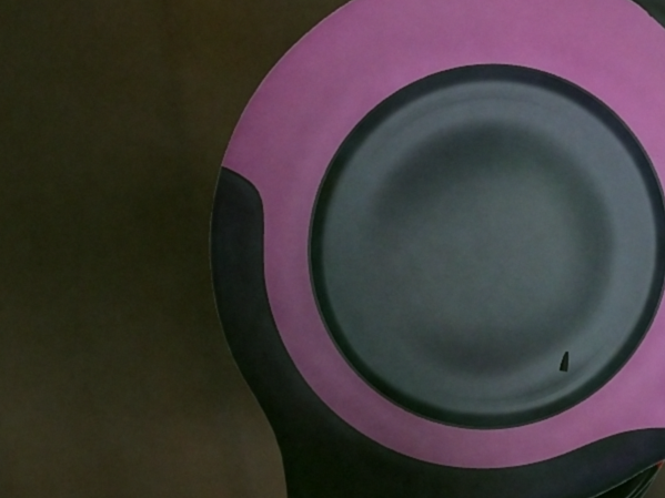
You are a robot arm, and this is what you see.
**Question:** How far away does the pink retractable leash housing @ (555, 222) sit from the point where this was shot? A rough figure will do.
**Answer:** 3 inches

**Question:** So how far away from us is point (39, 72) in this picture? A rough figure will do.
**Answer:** 8 inches

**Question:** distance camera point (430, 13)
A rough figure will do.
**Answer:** 3 inches

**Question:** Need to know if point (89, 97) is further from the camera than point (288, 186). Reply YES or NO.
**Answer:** YES

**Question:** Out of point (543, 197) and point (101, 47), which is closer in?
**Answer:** point (543, 197)

